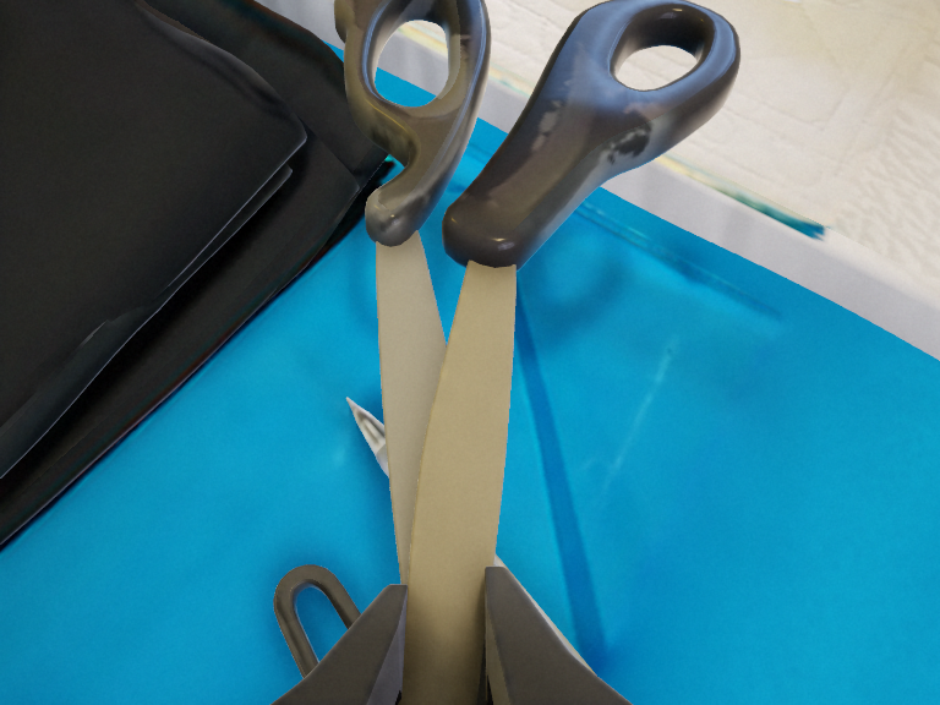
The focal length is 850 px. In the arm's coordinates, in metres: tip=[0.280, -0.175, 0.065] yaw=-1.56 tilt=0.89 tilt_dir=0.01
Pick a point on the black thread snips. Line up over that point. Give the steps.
Black thread snips: pixel (310, 573)
Spot straight below the gripper: (457, 697)
Error right in the picture ≈ -0.040 m
Error up in the picture ≈ 0.030 m
Picture right, in the arm's axes = (cos(yaw), sin(yaw)) = (cos(-1.56), sin(-1.56)) = (0.011, -1.000)
Picture up, in the arm's axes = (-sin(yaw), cos(yaw)) = (1.000, 0.011)
Move = error right × picture right + error up × picture up = -0.040 × (0.011, -1.000) + 0.030 × (1.000, 0.011) = (0.030, 0.040) m
New position = tip + move = (0.280, -0.175) + (0.030, 0.040) = (0.310, -0.135) m
Length of the move = √(0.030² + 0.040²) = 0.050 m
Lined up before moving (within 0.02 m)? 0.050 ≥ 0.02, so no
